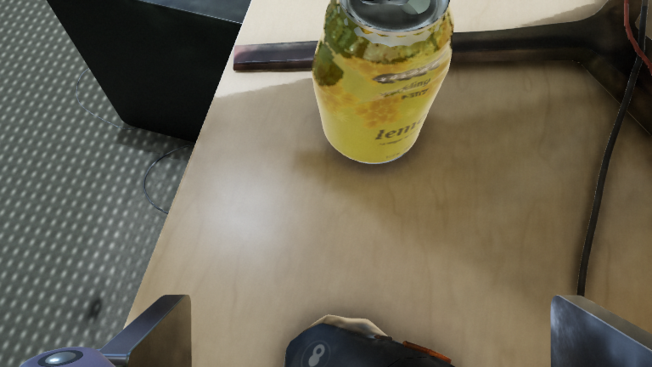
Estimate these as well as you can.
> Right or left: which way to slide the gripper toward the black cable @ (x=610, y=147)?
Right.
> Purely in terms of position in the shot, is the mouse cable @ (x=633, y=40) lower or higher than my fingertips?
Higher.
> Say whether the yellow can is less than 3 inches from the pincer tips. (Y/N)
N.
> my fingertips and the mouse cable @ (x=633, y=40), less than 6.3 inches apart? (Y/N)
N.
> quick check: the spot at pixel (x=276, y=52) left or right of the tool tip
Left.
